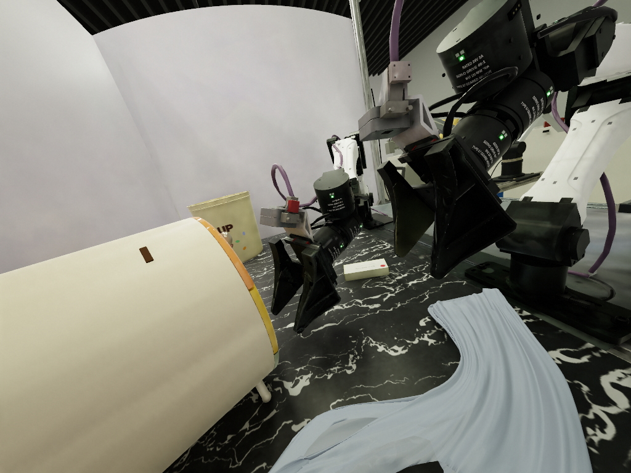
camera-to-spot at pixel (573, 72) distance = 19.3 cm
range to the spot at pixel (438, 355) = 28.3 cm
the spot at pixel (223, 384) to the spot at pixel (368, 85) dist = 127.1 cm
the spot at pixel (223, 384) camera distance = 19.1 cm
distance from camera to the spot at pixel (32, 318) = 14.0 cm
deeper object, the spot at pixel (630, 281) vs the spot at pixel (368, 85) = the spot at pixel (368, 85)
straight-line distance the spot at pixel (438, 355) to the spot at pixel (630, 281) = 33.9 cm
